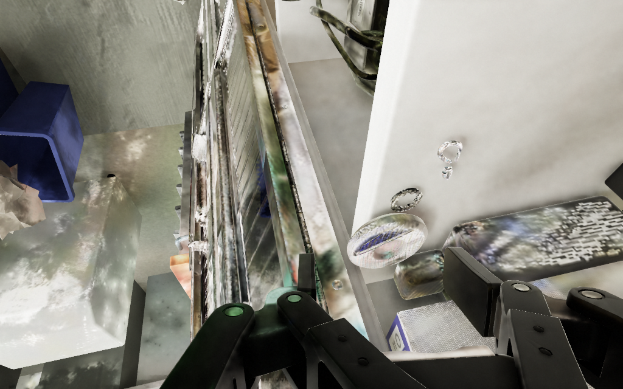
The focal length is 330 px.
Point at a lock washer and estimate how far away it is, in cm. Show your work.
Pixel: (393, 204)
Edges: (390, 207), (421, 192)
Size in pixels = √((421 - 390)² + (207 - 192)²) = 34 px
Physical size ≈ 1.6 cm
Depth = focal length · physical size / size in pixels = 330 · 1.6 / 34 = 15.5 cm
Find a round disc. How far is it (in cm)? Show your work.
Pixel: (390, 247)
Edges: (347, 253), (426, 227)
Size in pixels = √((426 - 347)² + (253 - 227)²) = 83 px
Physical size ≈ 4.3 cm
Depth = focal length · physical size / size in pixels = 330 · 4.3 / 83 = 17.1 cm
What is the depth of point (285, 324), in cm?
10.4
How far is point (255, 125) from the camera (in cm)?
29.9
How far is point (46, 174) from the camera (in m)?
1.43
